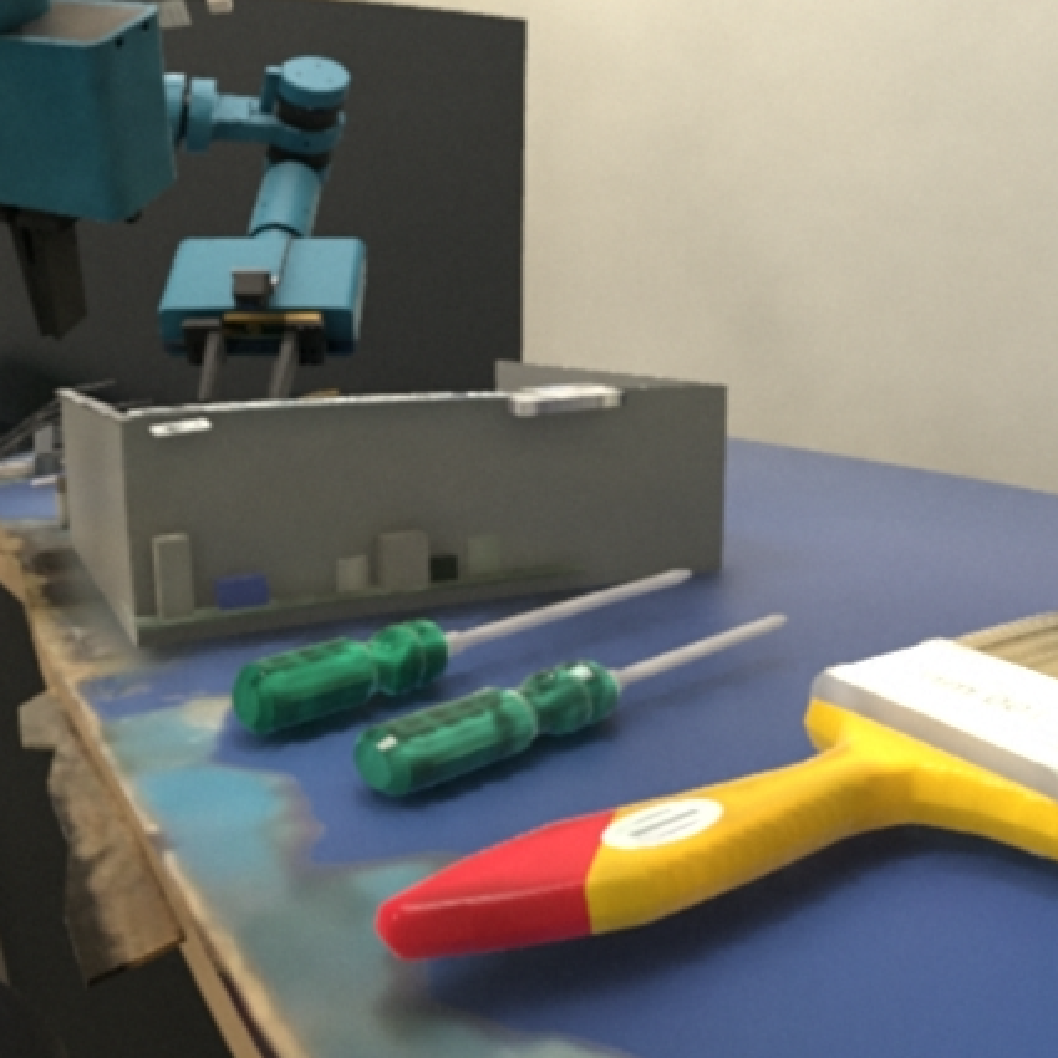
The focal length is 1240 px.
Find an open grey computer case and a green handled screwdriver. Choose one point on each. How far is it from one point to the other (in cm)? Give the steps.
Open grey computer case: at (471, 504), depth ≈ 54.2 cm
Green handled screwdriver: at (307, 680), depth ≈ 38.4 cm
Gap in the image plane ≈ 8.6 cm
Depth gap = 54.2 - 38.4 = 15.8 cm
Distance = √(gap in the image plane² + depth gap²) = √(8.6² + 15.8²) = 18.0 cm
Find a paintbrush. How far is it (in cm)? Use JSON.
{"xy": [1026, 703], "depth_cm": 33.2}
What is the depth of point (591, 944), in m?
0.27
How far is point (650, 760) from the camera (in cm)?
37.3
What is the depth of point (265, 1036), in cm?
22.7
